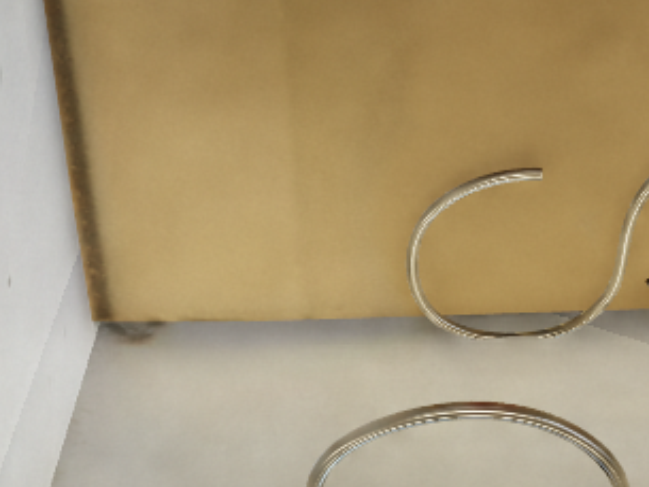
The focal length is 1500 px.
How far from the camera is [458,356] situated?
0.243 m

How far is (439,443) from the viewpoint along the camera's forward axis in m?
0.222

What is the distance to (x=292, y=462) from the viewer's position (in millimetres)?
218

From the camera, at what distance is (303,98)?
8.72 inches

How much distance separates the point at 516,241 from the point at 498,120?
22 mm

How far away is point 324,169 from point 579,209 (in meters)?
0.040

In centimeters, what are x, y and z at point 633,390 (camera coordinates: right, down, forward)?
(4.8, 2.3, 23.3)

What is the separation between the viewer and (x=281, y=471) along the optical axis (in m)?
0.217

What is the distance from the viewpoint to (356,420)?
22.7 cm

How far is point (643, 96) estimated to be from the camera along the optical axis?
22.2 centimetres

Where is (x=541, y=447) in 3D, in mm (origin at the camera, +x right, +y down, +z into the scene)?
(32, 30, 220)

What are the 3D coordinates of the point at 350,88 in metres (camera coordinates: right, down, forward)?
(0.004, -0.023, 0.221)

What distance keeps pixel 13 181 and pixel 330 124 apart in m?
0.051

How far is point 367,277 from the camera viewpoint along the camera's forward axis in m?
0.240

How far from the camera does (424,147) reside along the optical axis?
0.227 metres
